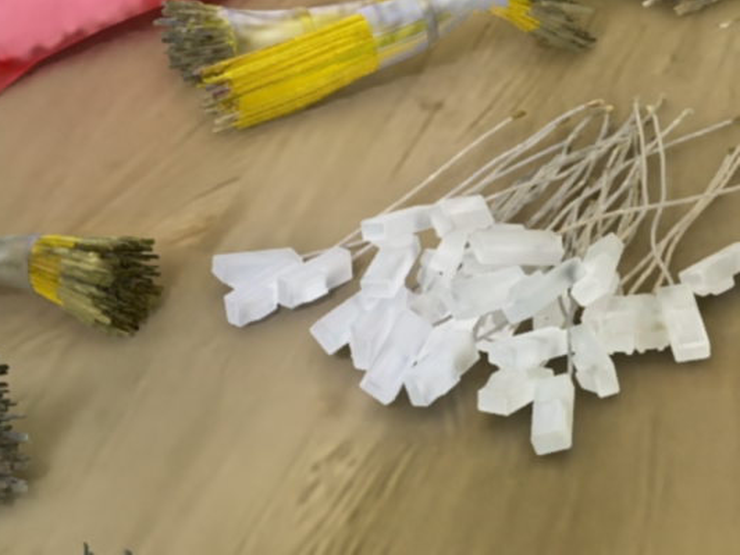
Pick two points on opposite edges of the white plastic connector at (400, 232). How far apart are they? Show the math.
True size ≈ 1.0 cm
Opposite edges: (395, 211), (404, 245)
Apparent size = √((404 - 395)² + (245 - 211)²) = 35 px
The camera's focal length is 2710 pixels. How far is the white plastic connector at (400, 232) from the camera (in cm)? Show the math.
Depth = focal length · true size / apparent size = 2710 · 1.0 / 35 = 77.4 cm
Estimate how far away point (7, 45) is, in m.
0.987
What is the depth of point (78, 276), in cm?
79.6
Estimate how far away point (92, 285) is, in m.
0.792
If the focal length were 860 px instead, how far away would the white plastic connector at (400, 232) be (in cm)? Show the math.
Depth = focal length · true size / apparent size = 860 · 1.0 / 35 = 24.6 cm
